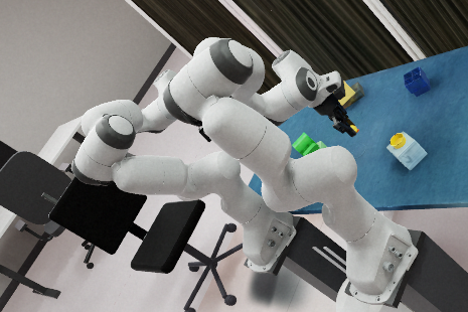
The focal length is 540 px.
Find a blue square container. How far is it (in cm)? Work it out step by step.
Location: (421, 82)
Opposite edges: (410, 71), (423, 93)
Span in pixels = √((423 - 410)² + (93 - 71)²) = 26 px
Physical span ≈ 8.5 cm
Distance from the camera = focal length · physical span / span in pixels = 540 · 8.5 / 26 = 176.5 cm
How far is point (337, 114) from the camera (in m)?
1.62
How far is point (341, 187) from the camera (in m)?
1.18
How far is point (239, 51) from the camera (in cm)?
108.2
